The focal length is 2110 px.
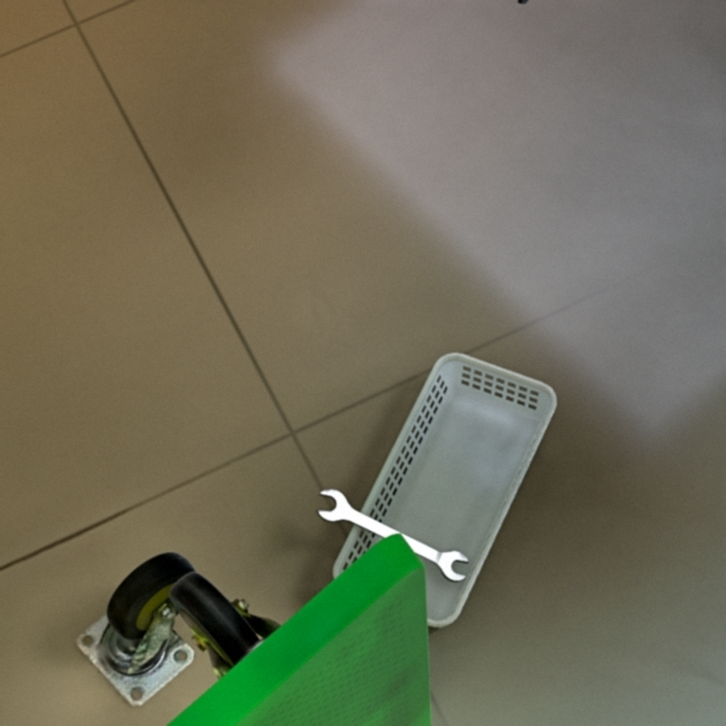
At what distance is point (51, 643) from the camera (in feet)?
6.678

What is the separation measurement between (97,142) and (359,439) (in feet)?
1.578

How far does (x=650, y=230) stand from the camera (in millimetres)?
2212

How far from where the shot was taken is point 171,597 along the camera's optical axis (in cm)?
161.7

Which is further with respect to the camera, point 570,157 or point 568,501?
point 570,157

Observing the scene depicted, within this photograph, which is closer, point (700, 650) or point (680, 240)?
point (700, 650)

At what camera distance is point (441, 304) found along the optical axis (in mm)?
2188

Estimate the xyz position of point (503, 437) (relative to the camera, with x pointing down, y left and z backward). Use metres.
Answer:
(0.074, -0.140, -2.104)

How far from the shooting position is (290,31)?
2.383m

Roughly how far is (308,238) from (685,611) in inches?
22.54

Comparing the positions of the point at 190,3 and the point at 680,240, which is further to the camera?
the point at 190,3

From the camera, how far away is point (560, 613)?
6.583 ft

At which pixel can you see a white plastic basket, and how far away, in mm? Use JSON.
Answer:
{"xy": [458, 440], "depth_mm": 2106}

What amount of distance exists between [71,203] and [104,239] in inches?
2.47

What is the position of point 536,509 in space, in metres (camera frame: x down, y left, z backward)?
(0.144, -0.170, -2.063)

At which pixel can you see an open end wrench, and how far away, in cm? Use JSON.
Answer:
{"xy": [431, 556], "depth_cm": 202.1}

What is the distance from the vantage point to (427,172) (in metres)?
2.272

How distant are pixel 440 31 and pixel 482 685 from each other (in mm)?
779

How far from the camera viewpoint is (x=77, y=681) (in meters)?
2.014
